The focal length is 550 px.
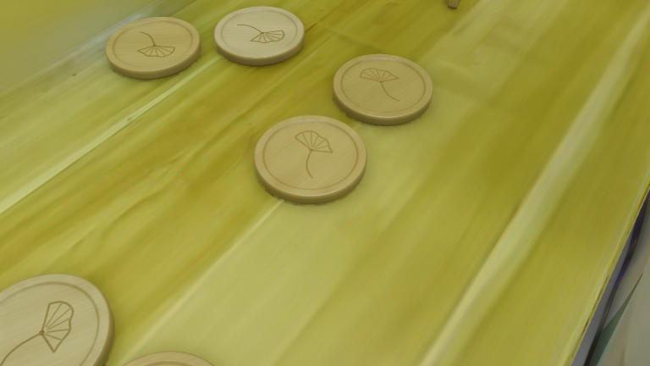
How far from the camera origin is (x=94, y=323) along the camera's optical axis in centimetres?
29.2

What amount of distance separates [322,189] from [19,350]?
189 mm

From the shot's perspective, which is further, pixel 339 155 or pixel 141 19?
pixel 141 19

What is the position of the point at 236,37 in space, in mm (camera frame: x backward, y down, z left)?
(-461, -122, 74)

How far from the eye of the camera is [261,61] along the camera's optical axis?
1.455 feet

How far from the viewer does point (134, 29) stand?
1.535ft

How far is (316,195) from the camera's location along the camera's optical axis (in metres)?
0.35

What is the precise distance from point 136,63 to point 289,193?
0.18m

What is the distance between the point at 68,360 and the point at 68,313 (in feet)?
0.09

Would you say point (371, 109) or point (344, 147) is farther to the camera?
point (371, 109)

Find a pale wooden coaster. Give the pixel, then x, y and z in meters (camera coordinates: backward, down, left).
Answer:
(286,36), at (-0.463, -0.124, 0.032)

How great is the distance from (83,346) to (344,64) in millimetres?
273

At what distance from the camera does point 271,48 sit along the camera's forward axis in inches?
17.76

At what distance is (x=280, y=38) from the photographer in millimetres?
460

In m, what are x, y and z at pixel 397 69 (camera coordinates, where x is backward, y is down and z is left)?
(-0.434, -0.089, -0.057)

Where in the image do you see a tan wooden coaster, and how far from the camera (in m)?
(371,86), 0.420 m

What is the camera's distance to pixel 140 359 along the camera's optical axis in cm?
27.8

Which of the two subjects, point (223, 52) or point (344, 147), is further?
point (223, 52)

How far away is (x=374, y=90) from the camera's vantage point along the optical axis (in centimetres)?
41.7
